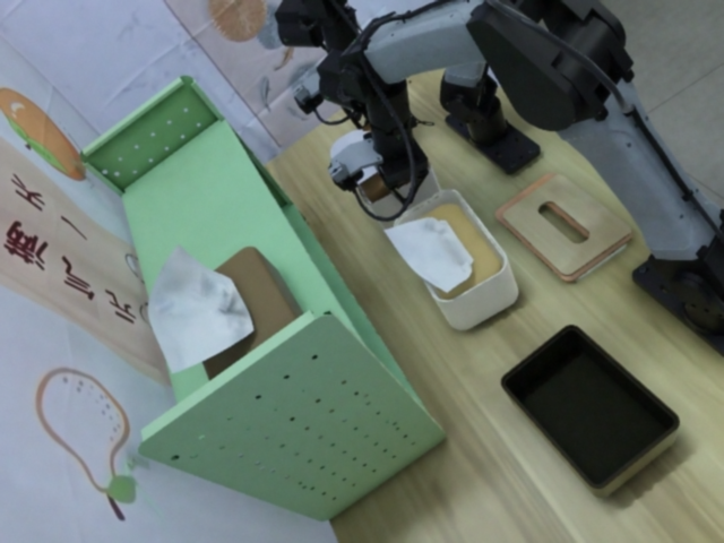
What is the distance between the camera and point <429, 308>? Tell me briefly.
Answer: Roughly 821 mm from the viewpoint.
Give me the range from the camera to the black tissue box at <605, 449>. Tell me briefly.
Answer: Its depth is about 622 mm.
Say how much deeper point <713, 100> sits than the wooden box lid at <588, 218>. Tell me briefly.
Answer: About 907 mm.
